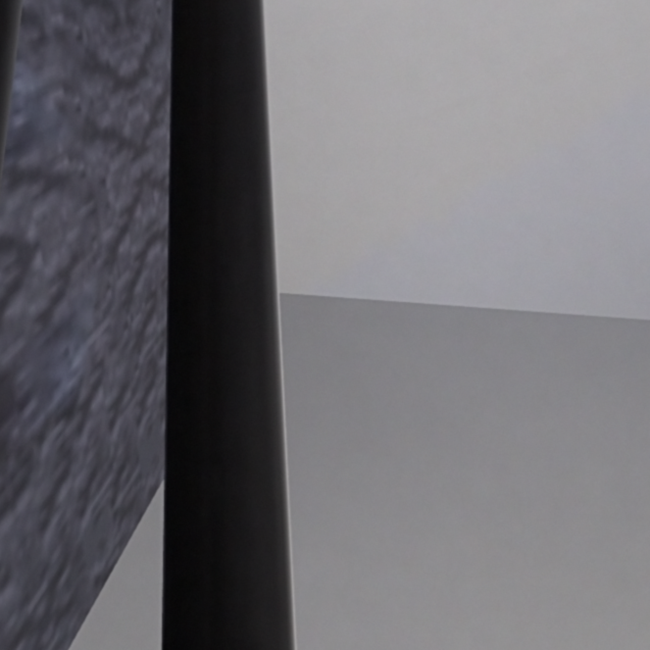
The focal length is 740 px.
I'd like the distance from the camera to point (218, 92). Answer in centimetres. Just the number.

11.3

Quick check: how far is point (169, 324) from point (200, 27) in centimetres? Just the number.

5.1

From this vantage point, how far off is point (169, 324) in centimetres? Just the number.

10.5

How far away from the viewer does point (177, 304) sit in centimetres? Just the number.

10.4

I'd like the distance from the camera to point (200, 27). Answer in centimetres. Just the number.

11.7

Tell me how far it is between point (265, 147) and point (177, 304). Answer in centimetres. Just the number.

3.0

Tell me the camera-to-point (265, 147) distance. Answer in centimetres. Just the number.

11.5

